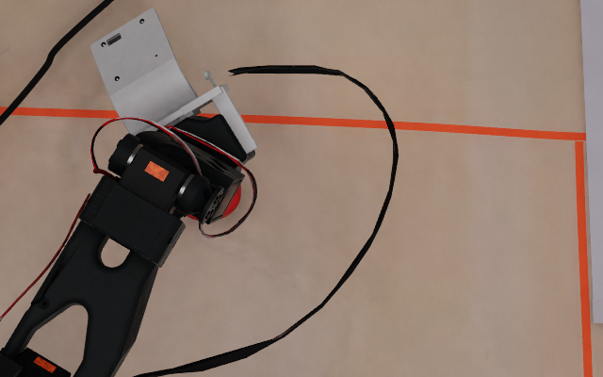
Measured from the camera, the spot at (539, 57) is 5.3 feet away.
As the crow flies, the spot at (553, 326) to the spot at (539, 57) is 0.6 feet.
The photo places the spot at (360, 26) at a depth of 5.3 feet.
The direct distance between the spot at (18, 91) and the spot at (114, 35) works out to 0.4 feet.
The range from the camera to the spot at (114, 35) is 4.9 feet.
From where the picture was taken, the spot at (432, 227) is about 5.2 feet away.
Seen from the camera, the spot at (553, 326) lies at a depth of 5.2 feet.
